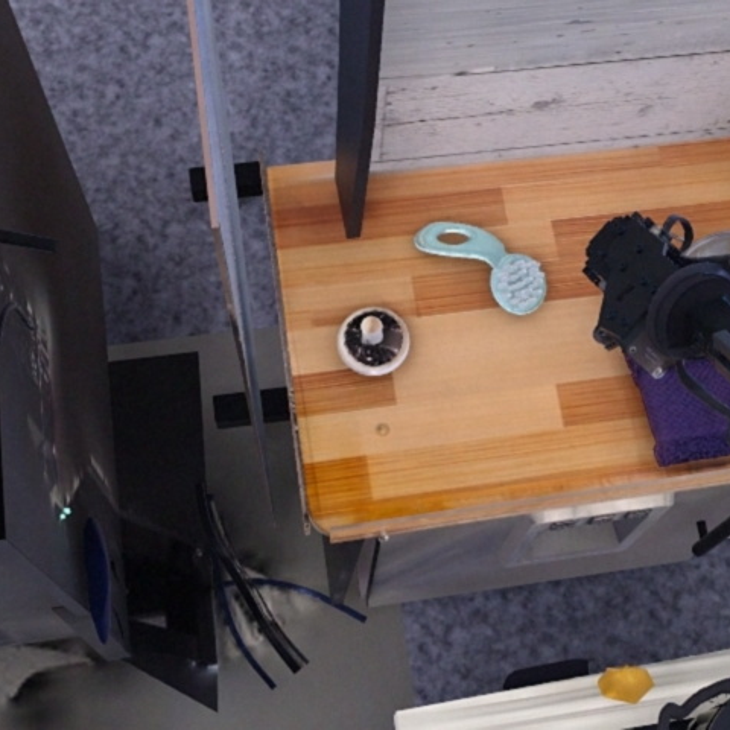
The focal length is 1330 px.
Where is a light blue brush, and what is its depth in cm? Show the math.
Position in the image: (517, 271)
Endpoints: (433, 223), (542, 299)
Size in pixels = √((542 − 433)² + (299 − 223)²) = 133 px
Physical size ≈ 9.4 cm
Depth = focal length × physical size ÷ size in pixels = 1330 × 9.4 ÷ 133 = 94.0 cm
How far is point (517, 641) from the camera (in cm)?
138.0
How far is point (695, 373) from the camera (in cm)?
91.4
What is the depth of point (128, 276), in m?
1.47
